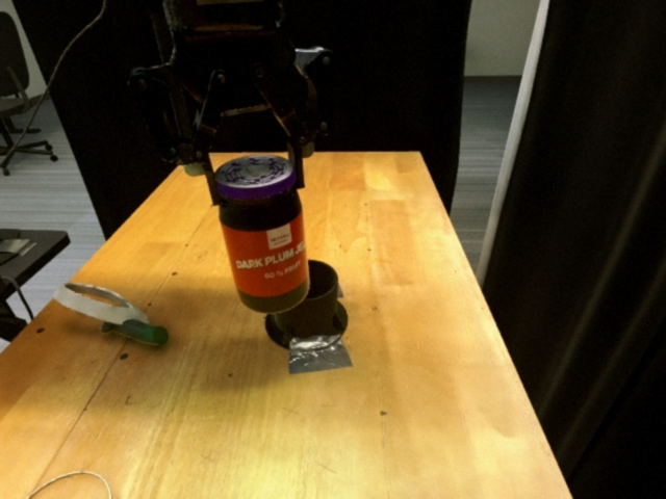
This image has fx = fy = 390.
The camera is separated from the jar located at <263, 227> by 0.309 meters.
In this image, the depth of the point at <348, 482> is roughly 0.336 meters.
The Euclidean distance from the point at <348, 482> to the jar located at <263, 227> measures 0.229 meters.
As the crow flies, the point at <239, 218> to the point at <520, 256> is 0.920 meters.
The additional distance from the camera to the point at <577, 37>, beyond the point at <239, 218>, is 0.449 meters.
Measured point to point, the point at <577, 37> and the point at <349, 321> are 0.720 meters apart.
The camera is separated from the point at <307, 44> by 0.920 meters.
